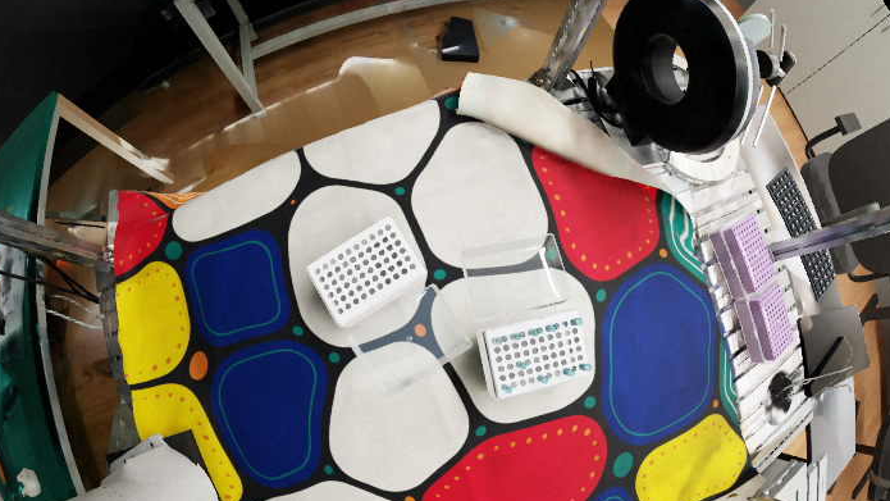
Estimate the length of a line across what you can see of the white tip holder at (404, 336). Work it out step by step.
Actual size ≈ 18.5 cm
Edges: (345, 239), (431, 375)
Size in the image = √((431 - 345)² + (375 - 239)²) = 161 px
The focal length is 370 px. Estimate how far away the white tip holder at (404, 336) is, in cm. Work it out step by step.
Depth = focal length × actual size / size in the image = 370 × 18.5 / 161 = 42.5 cm
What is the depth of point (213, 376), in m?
0.445
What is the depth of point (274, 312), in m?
0.458
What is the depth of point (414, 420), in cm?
44.5
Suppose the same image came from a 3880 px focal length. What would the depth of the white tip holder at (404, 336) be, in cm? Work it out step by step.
Depth = focal length × actual size / size in the image = 3880 × 18.5 / 161 = 445.8 cm
